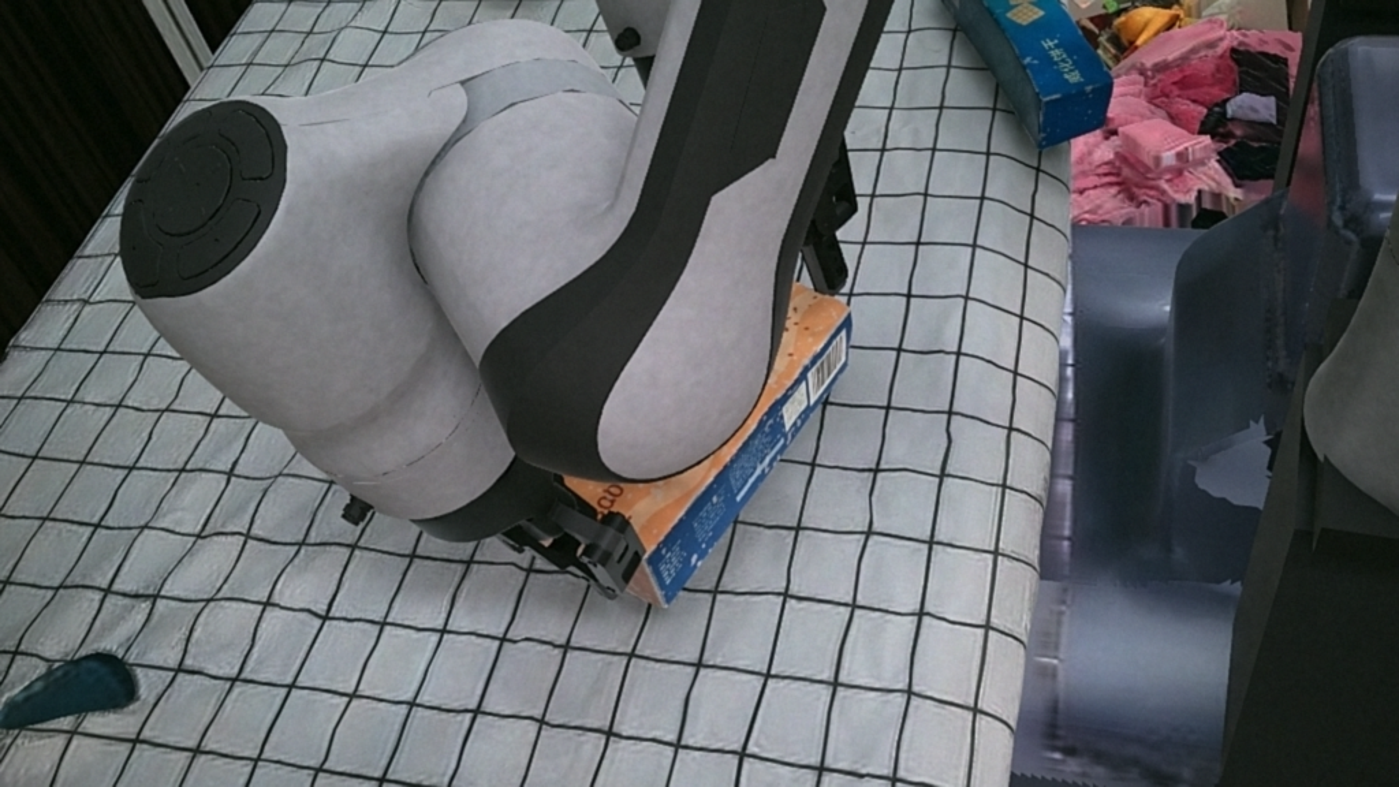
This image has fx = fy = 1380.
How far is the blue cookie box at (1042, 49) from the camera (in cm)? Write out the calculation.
Actual size ≈ 7.1 cm
Opposite edges: (996, 80), (1077, 27)
Size in pixels = √((1077 - 996)² + (80 - 27)²) = 97 px
Depth = focal length × actual size / size in pixels = 1380 × 7.1 / 97 = 101.0 cm
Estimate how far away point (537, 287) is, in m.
0.42
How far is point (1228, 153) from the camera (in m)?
1.51
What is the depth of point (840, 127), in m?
0.41
